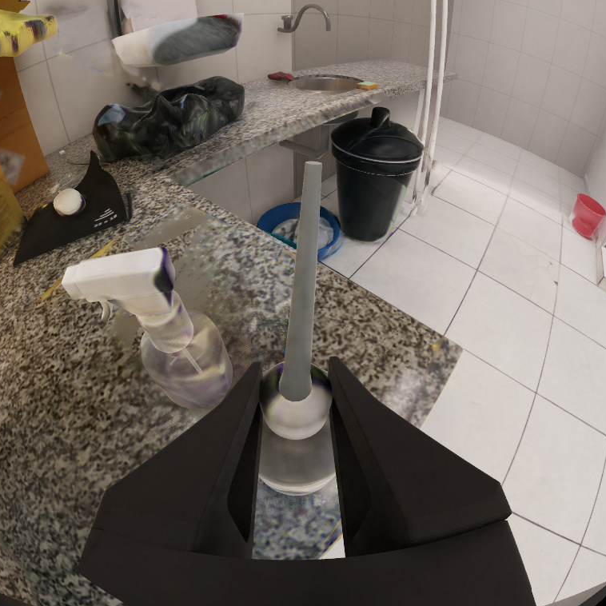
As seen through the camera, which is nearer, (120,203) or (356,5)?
(120,203)

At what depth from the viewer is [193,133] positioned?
1.726ft

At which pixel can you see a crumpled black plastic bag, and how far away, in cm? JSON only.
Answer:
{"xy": [129, 134], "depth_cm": 48.0}

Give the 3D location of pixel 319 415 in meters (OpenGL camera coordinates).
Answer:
(0.005, -0.036, -0.097)

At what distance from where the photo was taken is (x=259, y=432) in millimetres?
101

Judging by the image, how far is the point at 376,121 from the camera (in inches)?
41.60

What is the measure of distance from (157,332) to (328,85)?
1.341m

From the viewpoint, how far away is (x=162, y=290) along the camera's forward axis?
6.13 inches

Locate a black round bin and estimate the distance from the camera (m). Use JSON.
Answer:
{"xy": [367, 179], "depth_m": 1.130}

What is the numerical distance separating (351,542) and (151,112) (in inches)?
25.50

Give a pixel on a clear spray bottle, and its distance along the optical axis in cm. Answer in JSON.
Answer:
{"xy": [189, 368], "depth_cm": 19.4}

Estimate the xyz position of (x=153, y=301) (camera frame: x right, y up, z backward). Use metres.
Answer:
(-0.083, -0.001, -0.161)

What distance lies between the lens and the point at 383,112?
102.2 cm

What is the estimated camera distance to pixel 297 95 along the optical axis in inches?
32.67

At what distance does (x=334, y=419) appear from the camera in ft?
0.326

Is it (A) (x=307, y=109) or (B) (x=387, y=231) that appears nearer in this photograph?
(A) (x=307, y=109)

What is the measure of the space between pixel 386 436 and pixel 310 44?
1561mm

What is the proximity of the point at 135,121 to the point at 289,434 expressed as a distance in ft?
2.166

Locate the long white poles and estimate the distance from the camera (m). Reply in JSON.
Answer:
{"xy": [428, 82], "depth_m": 1.046}

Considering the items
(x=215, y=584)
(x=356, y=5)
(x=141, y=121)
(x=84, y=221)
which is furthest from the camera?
(x=356, y=5)

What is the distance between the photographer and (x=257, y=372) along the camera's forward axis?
0.331 ft
